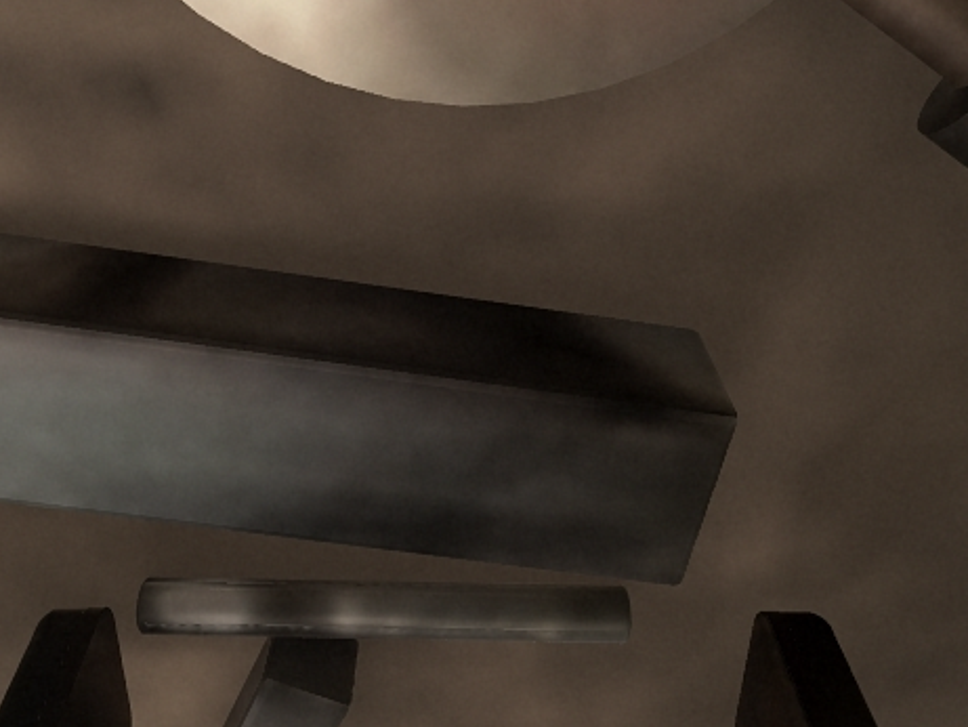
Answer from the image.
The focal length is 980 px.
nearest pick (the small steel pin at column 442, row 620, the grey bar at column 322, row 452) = grey bar
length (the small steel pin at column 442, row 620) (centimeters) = 5.5
